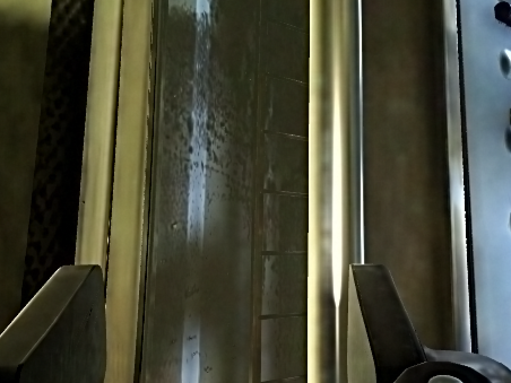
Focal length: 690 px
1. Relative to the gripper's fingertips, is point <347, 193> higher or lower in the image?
In the image, point <347, 193> appears higher than the gripper's fingertips.
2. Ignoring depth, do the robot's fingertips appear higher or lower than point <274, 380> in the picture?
The robot's fingertips are higher in the picture.
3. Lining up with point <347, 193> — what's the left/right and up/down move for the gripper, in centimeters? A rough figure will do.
The offset is 3 cm to the right and 0 cm up.
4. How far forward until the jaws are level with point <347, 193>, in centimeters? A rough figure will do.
7 cm forward.
